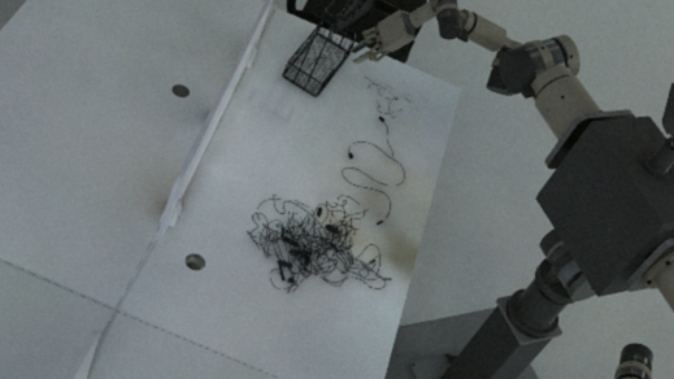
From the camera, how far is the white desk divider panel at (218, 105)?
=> 2.32 metres.
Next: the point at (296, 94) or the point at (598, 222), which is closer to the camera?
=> The point at (598, 222).
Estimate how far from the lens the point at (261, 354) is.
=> 2.17 metres.
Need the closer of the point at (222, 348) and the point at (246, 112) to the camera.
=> The point at (222, 348).
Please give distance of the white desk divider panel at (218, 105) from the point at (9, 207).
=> 0.52 metres.
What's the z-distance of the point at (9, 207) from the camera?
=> 2.20 metres.
